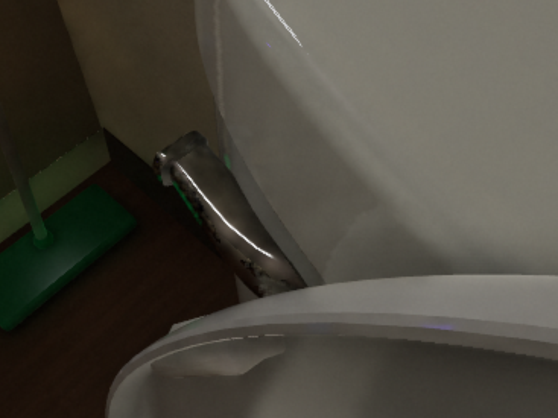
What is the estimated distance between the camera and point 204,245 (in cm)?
95.4

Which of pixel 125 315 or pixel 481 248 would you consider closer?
pixel 481 248

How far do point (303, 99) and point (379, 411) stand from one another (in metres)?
0.047

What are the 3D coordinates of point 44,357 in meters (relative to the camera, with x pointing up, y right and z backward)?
(-0.214, -0.338, -0.853)

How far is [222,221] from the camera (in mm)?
140

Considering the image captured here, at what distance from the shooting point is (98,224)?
94.0cm

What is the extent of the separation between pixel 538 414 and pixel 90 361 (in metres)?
0.869

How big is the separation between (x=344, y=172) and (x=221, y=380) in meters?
0.060

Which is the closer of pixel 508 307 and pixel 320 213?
pixel 508 307

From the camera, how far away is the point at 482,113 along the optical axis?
8.1cm

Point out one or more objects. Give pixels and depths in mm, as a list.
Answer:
- shiny cylinder (231, 230): 138 mm

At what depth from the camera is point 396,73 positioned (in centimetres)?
8.5

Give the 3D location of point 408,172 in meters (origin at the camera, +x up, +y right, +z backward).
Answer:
(0.005, 0.017, -0.077)

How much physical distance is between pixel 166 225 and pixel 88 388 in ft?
0.903

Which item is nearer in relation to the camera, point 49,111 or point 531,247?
point 531,247

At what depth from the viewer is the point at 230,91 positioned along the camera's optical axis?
117 millimetres

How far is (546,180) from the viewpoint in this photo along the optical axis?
0.076 m

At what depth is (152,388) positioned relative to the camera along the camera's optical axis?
166 mm
